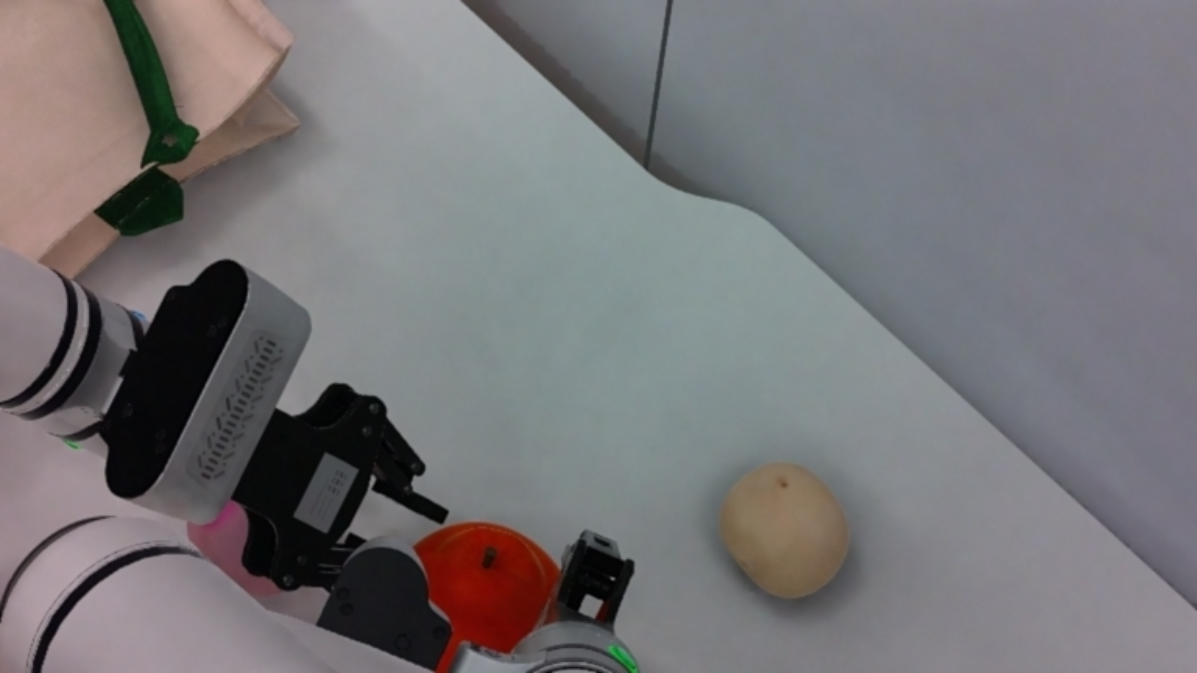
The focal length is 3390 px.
estimated depth of the beige round food:
151 centimetres
the beige round food width estimate:
5 centimetres
